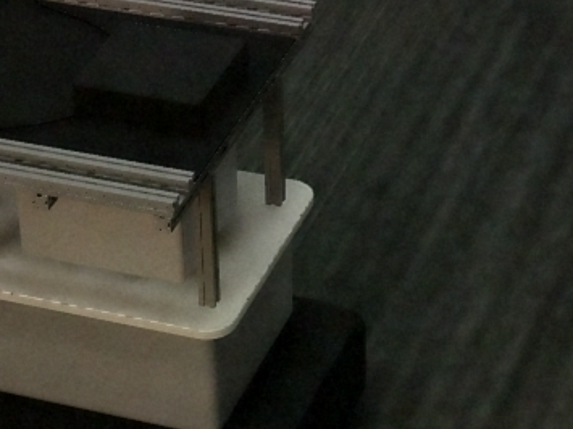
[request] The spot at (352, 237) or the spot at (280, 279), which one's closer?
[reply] The spot at (280, 279)
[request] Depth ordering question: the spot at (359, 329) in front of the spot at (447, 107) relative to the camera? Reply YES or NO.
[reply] YES
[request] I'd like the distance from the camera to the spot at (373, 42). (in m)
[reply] 6.05 meters
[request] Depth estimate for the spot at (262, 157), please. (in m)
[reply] 5.62 meters
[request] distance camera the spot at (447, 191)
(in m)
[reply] 5.49 meters
